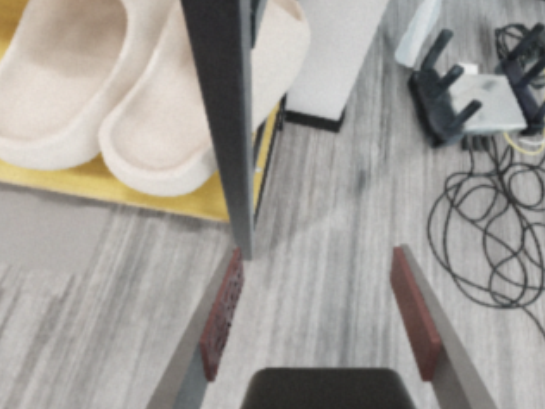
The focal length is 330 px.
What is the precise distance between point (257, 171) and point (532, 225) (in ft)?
1.998

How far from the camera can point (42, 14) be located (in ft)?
1.070

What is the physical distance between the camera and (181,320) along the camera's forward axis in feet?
1.837

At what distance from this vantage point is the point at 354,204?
0.652m

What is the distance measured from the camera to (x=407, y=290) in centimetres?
11.9

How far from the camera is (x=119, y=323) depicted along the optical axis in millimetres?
555

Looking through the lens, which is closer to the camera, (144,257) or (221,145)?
(221,145)

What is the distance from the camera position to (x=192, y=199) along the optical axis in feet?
1.718

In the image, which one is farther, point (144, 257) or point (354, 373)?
point (144, 257)

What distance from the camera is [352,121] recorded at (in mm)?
728

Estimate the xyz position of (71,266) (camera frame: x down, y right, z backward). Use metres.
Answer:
(0.104, -0.312, -0.586)

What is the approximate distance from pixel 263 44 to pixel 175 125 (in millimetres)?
106

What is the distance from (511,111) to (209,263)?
754 millimetres

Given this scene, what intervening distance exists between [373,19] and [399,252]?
1.447 feet

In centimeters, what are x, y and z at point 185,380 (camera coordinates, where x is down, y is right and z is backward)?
(4.8, -2.2, -9.3)

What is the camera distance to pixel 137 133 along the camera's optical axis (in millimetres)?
306
